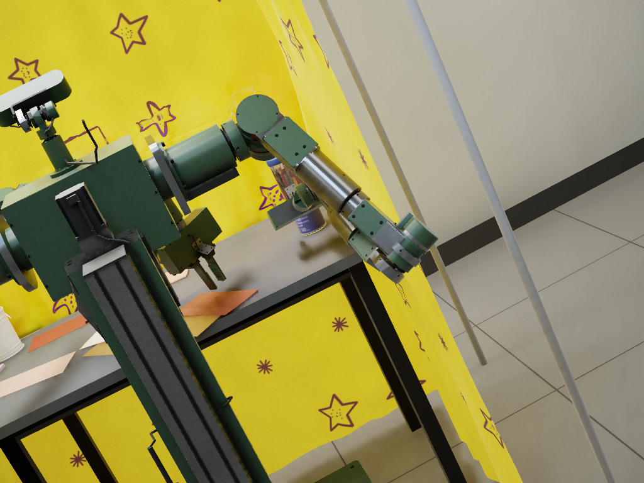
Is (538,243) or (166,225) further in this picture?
(538,243)

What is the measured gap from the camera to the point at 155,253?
1.934 m

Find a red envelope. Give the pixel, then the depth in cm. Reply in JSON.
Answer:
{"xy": [234, 299], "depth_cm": 227.2}

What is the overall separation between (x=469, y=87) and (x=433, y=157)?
29.1cm

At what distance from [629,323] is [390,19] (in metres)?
1.429

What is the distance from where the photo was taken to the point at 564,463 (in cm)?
248.8

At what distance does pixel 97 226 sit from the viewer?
70.79 inches

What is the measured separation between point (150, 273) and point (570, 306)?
175.9 centimetres

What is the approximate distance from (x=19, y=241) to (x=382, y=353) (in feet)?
4.100

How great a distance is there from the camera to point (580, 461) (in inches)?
97.12

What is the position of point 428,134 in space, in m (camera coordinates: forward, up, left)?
(3.827, 0.398, -0.398)

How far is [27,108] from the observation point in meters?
1.946

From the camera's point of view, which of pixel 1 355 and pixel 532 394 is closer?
pixel 1 355

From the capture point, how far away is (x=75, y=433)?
277.6 centimetres

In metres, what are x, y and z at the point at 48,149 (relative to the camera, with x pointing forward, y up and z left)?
(1.934, 0.173, 0.516)

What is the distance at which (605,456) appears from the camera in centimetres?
210.8

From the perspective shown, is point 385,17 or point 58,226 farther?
point 385,17

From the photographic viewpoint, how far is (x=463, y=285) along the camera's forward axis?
3715mm

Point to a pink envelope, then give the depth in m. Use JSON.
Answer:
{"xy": [19, 379], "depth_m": 2.427}
